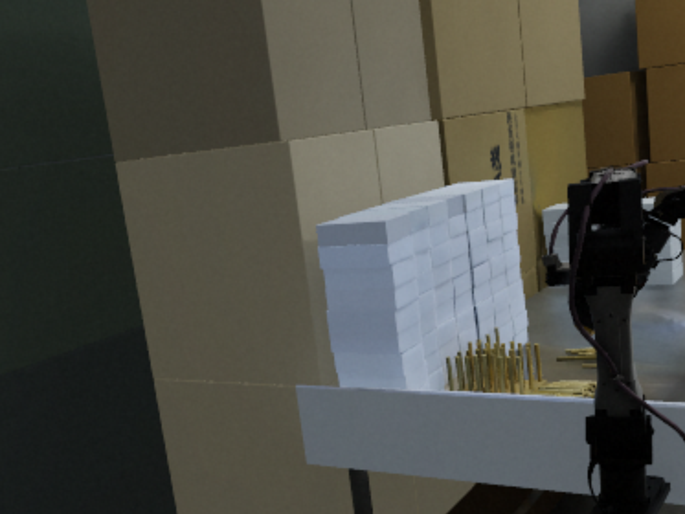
Q1. Along the viewing direction, how far away is point (460, 155)?
A1. 2.32 m.

Q2. Find the distance between the white box at (370, 279) and the camera.
A2. 1.63 m.

Q3. camera to point (516, 164) longer than camera to point (379, 346)? Reply YES or NO.
A3. YES.

Q4. quick check: point (529, 311) or point (379, 226) closer to cam?
A4. Point (379, 226).

Q5. Is point (338, 298) less than 0.69 m from the camera? Reply YES or NO.
A5. NO.

Q6. What's the camera depth reading for point (414, 351)?
A6. 1.66 m.

